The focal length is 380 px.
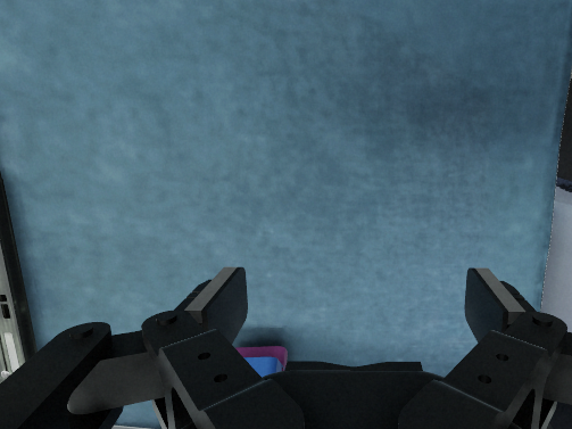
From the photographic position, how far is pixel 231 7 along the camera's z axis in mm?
349

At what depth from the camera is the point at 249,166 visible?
1.247 ft

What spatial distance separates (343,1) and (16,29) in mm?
292

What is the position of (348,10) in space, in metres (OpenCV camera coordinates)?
(0.064, -0.180, 0.327)

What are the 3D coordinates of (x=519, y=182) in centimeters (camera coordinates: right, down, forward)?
(23.2, -3.2, 32.7)

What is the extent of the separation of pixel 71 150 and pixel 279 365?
28.6 cm

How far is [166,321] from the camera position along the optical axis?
10.9 centimetres

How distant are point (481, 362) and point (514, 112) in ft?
1.072

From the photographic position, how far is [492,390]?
62 millimetres

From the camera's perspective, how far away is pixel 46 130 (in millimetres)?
413

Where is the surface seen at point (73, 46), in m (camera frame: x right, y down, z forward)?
(-0.176, -0.152, 0.388)

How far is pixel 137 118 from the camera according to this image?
392mm

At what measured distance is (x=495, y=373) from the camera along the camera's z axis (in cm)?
6.6

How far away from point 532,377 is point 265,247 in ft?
1.099

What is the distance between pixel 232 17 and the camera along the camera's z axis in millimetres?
351

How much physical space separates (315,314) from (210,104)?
23.2 cm

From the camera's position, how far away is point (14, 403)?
3.36 inches
